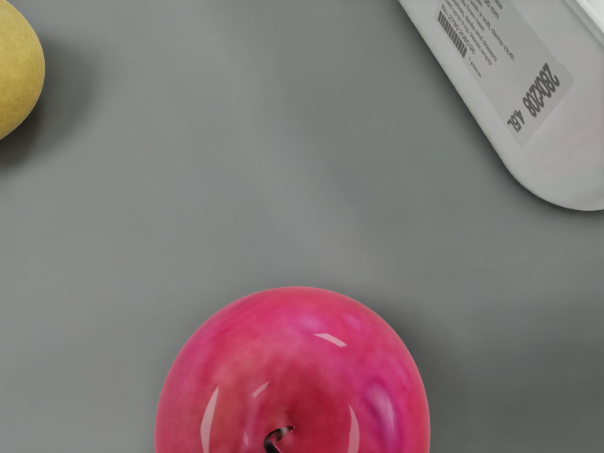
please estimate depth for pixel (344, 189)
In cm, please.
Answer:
22.1
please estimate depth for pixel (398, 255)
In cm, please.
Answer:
21.2
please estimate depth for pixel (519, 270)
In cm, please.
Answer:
21.1
